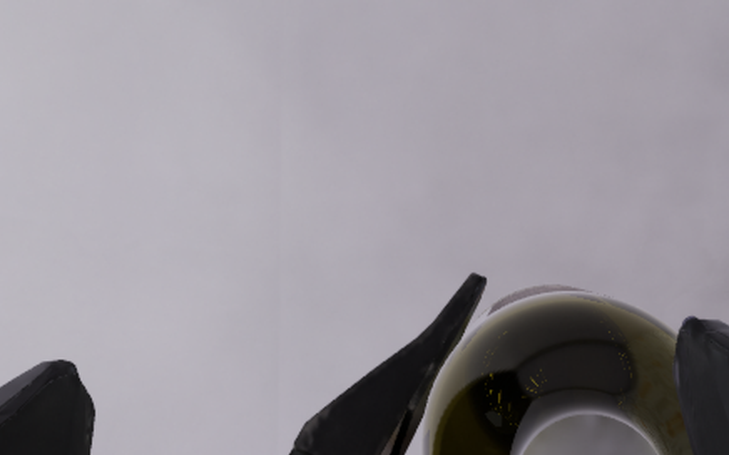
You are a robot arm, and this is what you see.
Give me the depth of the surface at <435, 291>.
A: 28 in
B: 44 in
A
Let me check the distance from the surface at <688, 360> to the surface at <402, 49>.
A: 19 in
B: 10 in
A
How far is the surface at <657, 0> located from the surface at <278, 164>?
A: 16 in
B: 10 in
B
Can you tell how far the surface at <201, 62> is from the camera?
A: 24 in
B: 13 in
A
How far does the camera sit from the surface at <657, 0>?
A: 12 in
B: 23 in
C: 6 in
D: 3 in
B
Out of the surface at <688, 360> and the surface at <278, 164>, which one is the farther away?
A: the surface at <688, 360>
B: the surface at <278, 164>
B
